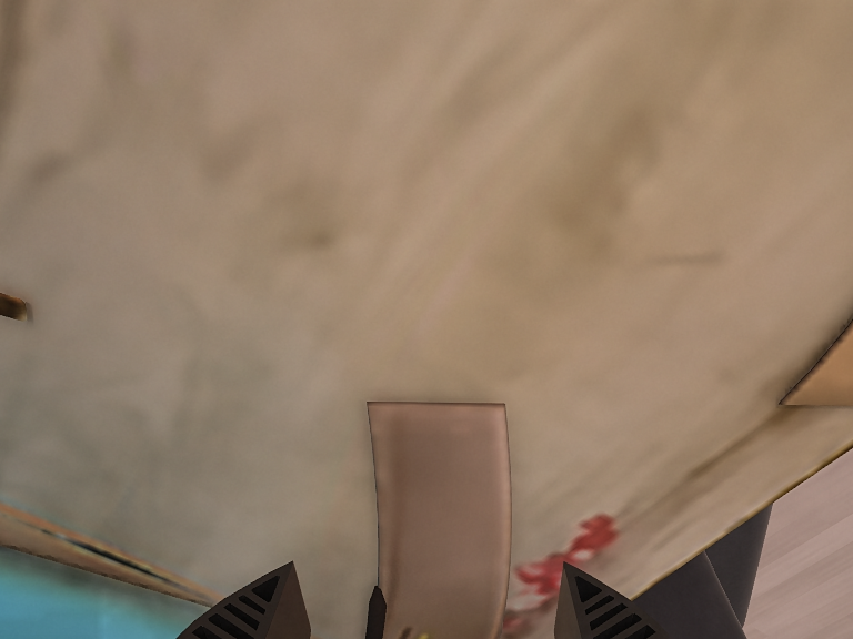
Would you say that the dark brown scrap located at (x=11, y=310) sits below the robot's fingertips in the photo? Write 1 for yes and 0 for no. 0.
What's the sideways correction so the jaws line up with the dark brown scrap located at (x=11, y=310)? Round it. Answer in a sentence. To line the gripper up with the dark brown scrap located at (x=11, y=310), it needs to move 4 inches left.
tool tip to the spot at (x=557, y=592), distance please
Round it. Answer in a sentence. The gap from the gripper tips to the spot at (x=557, y=592) is around 3 inches.
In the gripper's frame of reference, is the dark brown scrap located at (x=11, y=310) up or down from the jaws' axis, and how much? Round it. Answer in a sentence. In tool coordinates, the vertical delta from the gripper's pointing axis to the dark brown scrap located at (x=11, y=310) is 2 inches up.
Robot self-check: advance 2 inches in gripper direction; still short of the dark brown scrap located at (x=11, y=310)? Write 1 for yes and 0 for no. 0
